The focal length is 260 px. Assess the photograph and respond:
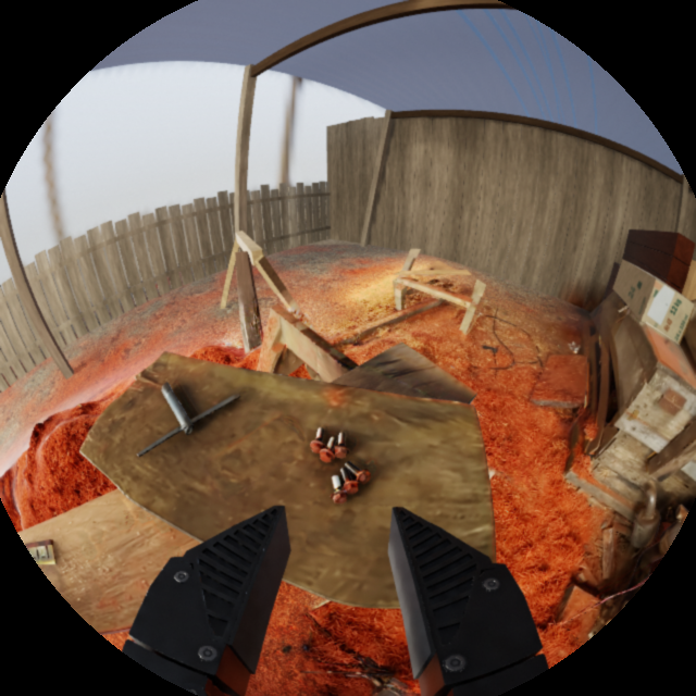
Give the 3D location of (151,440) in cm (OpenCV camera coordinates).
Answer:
(-18.0, 8.5, 18.1)

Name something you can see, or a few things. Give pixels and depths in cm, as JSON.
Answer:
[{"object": "cardboard box", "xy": [628, 287], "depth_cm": 71.4}]

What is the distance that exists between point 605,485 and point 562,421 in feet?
1.594

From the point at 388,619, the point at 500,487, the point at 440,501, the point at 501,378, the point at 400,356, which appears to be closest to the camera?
the point at 440,501

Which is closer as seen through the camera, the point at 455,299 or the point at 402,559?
the point at 402,559

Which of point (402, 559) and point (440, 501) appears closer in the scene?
point (402, 559)

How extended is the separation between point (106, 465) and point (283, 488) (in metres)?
0.177

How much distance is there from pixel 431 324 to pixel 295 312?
3.328ft

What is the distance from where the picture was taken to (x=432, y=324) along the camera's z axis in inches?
75.27

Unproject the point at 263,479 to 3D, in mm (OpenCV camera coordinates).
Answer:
(-63, 98, 171)

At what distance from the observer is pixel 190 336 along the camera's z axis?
5.590 feet

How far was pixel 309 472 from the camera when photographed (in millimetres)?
179

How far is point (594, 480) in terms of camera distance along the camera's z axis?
651 millimetres

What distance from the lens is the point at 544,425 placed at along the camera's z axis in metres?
1.079

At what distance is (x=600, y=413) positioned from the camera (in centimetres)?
78.7

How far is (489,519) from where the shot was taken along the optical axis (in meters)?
0.143

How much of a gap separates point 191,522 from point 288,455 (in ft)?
0.311

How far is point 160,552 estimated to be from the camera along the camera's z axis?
0.488 ft
